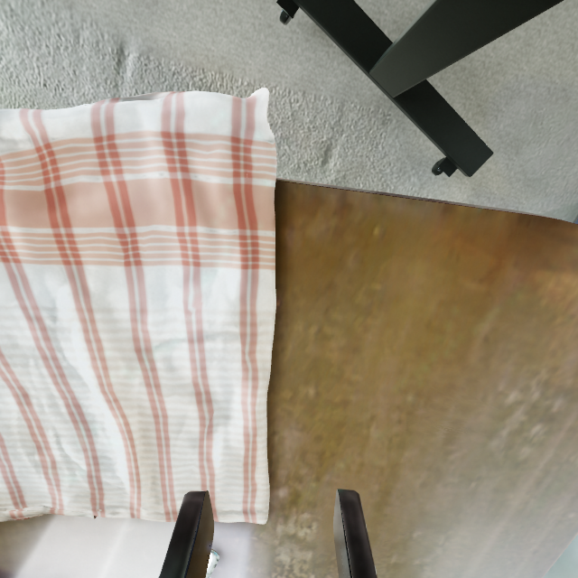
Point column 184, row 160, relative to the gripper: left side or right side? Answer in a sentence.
With respect to the fingers, point column 184, row 160 is located on the left.
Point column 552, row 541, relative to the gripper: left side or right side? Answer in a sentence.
With respect to the fingers, point column 552, row 541 is located on the right.
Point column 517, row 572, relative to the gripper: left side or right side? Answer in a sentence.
With respect to the fingers, point column 517, row 572 is located on the right.
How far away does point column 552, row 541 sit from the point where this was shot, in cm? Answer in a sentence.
From the viewpoint of this photo, point column 552, row 541 is 25.1 cm away.
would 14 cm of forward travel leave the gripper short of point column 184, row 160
no
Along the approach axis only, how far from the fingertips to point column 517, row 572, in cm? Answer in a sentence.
The fingertips would draw level with point column 517, row 572 after a forward move of 8.6 cm.
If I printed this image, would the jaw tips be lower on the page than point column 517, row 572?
No.
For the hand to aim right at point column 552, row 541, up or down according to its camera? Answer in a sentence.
Seen from the hand camera, aiming at point column 552, row 541 calls for a shift down.
